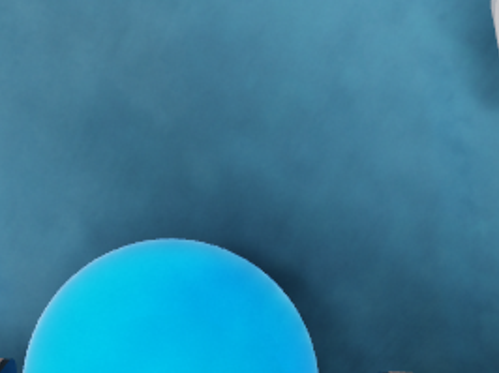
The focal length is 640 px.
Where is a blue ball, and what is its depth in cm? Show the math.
Location: (156, 334)
Opposite edges: (24, 367), (317, 367)
Size in pixels = 317 - 24 = 293 px
Actual size ≈ 5.8 cm
Depth = focal length · actual size / size in pixels = 640 · 5.8 / 293 = 12.7 cm
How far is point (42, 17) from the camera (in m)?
0.16
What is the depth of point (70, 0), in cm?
15.8
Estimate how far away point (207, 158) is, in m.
0.17
